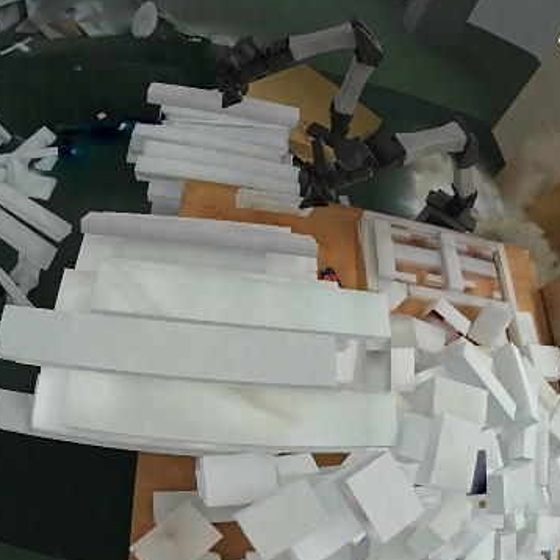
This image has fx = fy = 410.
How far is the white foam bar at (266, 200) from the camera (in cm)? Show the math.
Physical size ≈ 16.1 cm
Opposite edges: (236, 197), (298, 205)
Size in the image = √((298 - 236)² + (205 - 197)²) = 63 px
Depth = focal length · physical size / size in the image = 410 · 16.1 / 63 = 104.8 cm
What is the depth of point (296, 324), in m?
0.636
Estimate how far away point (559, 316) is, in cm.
111.4
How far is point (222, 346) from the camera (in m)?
0.567
